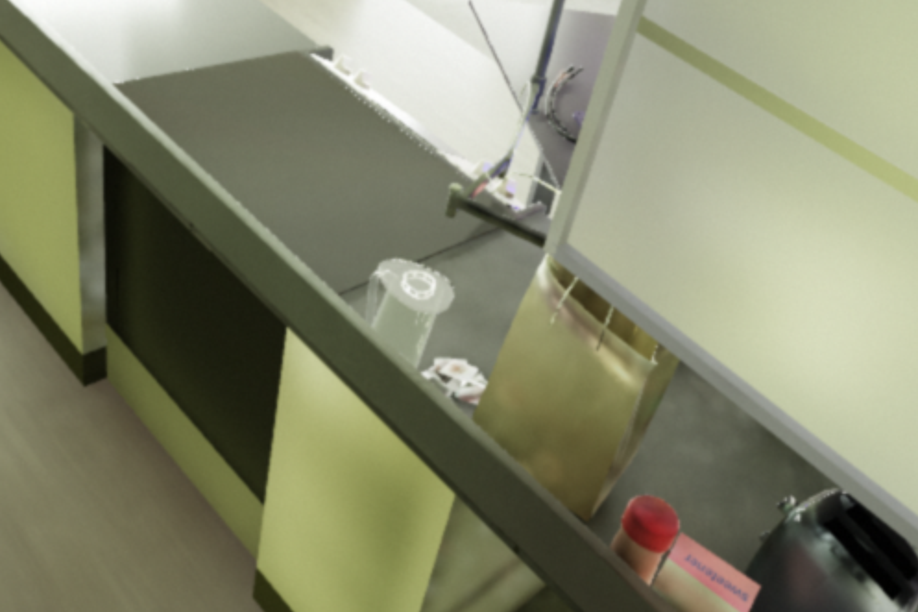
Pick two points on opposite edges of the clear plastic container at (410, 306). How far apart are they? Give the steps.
Real size ~ 12.1 cm
Edges: (369, 289), (433, 323)
Size in the image = sqrt((433 - 369)**2 + (323 - 289)**2) = 72 px
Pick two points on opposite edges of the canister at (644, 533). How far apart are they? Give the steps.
Real size ~ 9.8 cm
Edges: (629, 565), (662, 499)
Size in the image = sqrt((662 - 629)**2 + (565 - 499)**2) = 74 px
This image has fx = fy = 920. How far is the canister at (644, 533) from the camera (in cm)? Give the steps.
Depth = focal length * real size / size in the image = 920 * 9.8 / 74 = 121.8 cm
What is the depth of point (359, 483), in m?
1.59
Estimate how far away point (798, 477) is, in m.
1.58
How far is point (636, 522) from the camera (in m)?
1.20
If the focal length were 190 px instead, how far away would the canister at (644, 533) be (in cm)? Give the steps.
Depth = focal length * real size / size in the image = 190 * 9.8 / 74 = 25.2 cm
